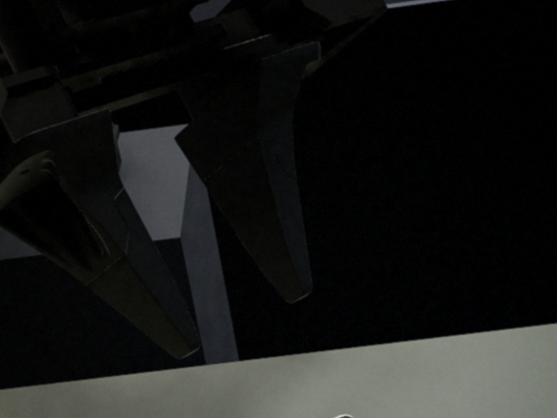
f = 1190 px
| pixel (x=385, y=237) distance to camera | 201.5 cm |
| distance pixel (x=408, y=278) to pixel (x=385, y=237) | 13.7 cm |
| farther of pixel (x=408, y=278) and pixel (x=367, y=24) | pixel (x=408, y=278) |
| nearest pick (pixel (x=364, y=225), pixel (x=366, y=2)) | pixel (x=366, y=2) |
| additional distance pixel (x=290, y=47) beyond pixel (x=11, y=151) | 9.2 cm |
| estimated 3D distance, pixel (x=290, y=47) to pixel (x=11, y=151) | 12.6 cm |
